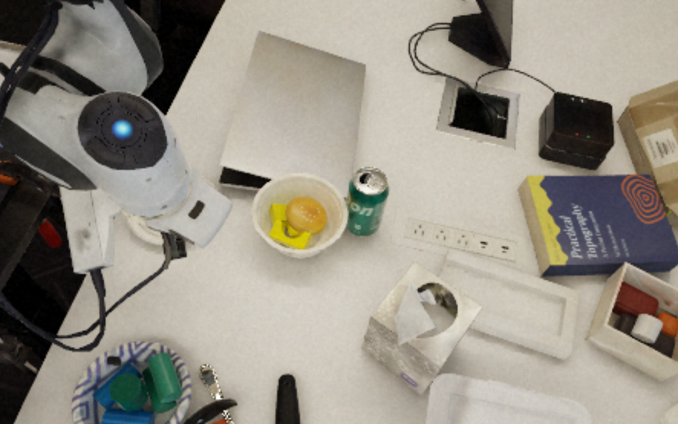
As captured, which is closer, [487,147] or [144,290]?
[144,290]

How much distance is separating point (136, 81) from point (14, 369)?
1289 millimetres

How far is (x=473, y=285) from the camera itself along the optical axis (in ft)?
2.888

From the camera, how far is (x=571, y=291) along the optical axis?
86.6 centimetres

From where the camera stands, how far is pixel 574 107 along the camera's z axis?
104.4 cm

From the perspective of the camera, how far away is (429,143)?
1061mm

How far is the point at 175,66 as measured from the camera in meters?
2.193

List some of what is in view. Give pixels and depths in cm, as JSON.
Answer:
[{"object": "white bowl", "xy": [286, 190], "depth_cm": 92.8}, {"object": "white tray", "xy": [518, 320], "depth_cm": 85.0}]

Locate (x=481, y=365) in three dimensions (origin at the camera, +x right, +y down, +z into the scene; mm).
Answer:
(218, 234, 815)

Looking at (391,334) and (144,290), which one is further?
(144,290)

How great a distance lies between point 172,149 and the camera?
19.69 inches

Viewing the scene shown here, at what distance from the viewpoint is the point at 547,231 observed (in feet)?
2.980

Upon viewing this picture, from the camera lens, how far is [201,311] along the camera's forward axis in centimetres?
83.4

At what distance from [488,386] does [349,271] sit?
0.304 metres

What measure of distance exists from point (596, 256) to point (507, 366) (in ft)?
0.808

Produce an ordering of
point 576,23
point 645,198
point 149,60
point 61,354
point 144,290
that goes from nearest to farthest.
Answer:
point 149,60 → point 61,354 → point 144,290 → point 645,198 → point 576,23

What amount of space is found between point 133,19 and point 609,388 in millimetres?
804

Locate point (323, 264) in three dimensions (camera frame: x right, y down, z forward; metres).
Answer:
(-0.025, 0.086, 0.895)
